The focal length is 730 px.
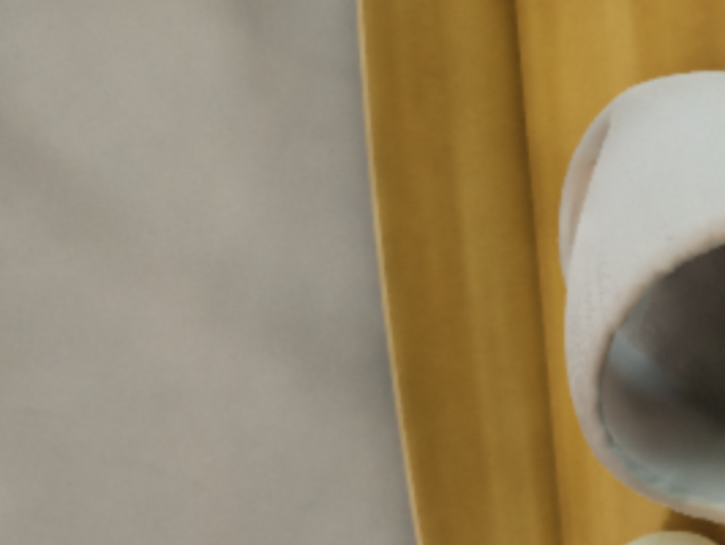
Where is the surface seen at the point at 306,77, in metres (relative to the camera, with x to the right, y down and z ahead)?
(-0.033, -0.105, 0.387)

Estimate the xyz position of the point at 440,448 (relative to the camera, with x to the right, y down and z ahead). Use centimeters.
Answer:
(3.8, 9.1, 36.7)

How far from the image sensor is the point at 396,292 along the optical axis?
0.354 metres

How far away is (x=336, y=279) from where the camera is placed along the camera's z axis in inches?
15.78

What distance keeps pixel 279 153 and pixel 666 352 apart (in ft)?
0.774

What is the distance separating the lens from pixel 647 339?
0.782ft

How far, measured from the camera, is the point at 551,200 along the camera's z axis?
0.339 metres

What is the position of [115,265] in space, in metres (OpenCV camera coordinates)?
(-0.133, -0.001, 0.377)

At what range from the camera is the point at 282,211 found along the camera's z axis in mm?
392

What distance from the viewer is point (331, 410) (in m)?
0.407

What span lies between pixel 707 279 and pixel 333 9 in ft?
0.873

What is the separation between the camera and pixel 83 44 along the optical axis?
0.362m

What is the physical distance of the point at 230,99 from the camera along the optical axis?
380 millimetres

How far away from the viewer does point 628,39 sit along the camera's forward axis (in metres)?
0.252
